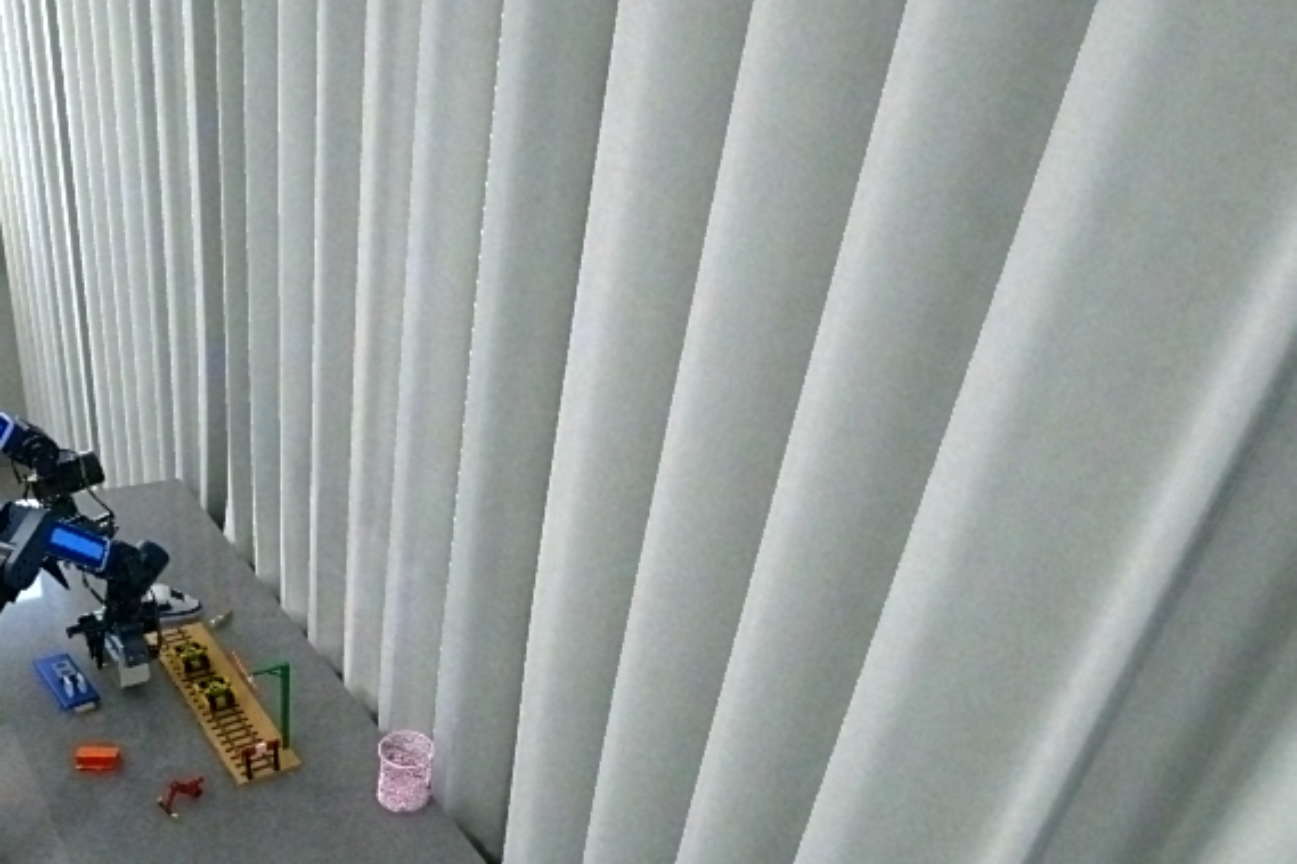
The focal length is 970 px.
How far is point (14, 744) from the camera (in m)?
1.586
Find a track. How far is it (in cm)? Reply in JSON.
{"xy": [231, 737], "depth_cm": 166.2}
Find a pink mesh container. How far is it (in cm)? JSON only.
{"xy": [409, 787], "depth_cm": 155.4}
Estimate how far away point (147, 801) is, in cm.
151.9
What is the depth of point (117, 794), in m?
1.523
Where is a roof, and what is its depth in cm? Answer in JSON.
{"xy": [60, 678], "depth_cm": 169.8}
